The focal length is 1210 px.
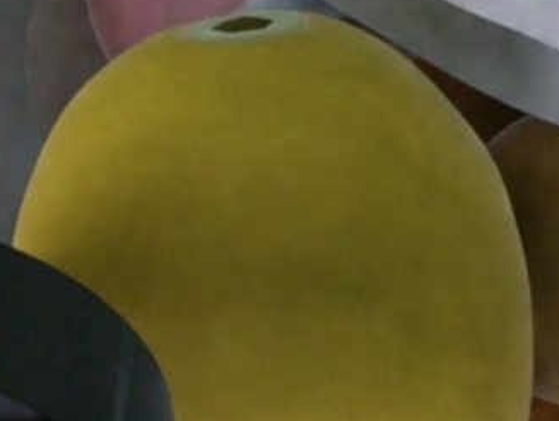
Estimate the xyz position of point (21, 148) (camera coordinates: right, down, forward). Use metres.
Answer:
(-0.051, -0.012, 0.241)

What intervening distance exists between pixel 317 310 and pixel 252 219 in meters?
0.011

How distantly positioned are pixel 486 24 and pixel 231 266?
0.145 feet

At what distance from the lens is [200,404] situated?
0.118 metres

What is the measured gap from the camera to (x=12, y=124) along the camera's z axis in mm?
241

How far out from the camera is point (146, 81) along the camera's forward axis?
126mm

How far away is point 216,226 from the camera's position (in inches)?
4.58

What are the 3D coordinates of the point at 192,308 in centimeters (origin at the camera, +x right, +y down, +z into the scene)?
(-0.8, 0.9, 11.6)

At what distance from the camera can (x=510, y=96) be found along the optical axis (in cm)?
15.1

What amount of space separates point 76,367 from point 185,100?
0.103 m

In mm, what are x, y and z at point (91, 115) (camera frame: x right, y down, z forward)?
(-20, -10, 128)

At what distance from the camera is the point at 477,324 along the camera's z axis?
126 mm

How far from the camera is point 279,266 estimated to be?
0.116 meters

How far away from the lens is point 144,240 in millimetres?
118

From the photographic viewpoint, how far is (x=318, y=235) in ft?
0.382
